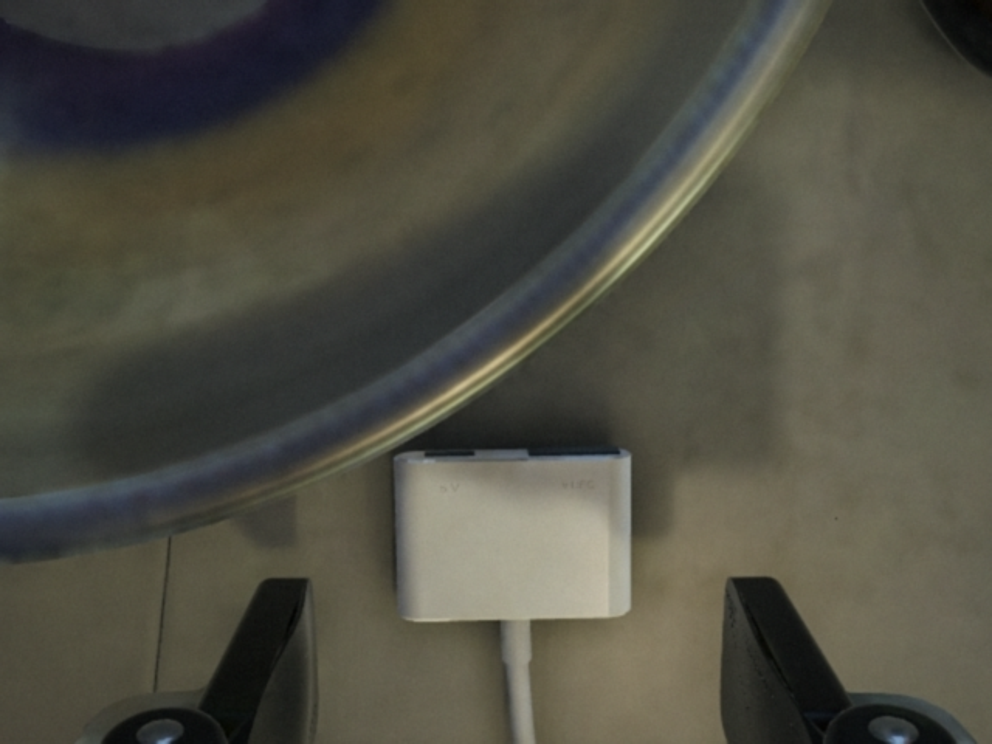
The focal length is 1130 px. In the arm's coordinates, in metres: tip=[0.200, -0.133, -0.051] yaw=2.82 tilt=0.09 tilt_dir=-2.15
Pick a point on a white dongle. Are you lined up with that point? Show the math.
White dongle: at (529, 540)
Going straight down, the gripper lands at: (511, 575)
Error right in the image ≈ 0.003 m
Error up in the image ≈ 0.006 m
Image right, in the arm's axes = (cos(yaw), sin(yaw)) = (cos(2.82), sin(2.82)) = (-0.949, 0.316)
Image up, in the arm's axes = (-sin(yaw), cos(yaw)) = (-0.316, -0.949)
Move = error right × image right + error up × image up = 0.003 × (-0.949, 0.316) + 0.006 × (-0.316, -0.949) = (-0.005, -0.005) m
Goal = tip + move = (0.200, -0.133) + (-0.005, -0.005) = (0.195, -0.138) m
Distance to move = √((-0.005)² + (-0.005)²) = 0.007 m
Lined up (within 0.02 m)? 0.007 < 0.02, so yes
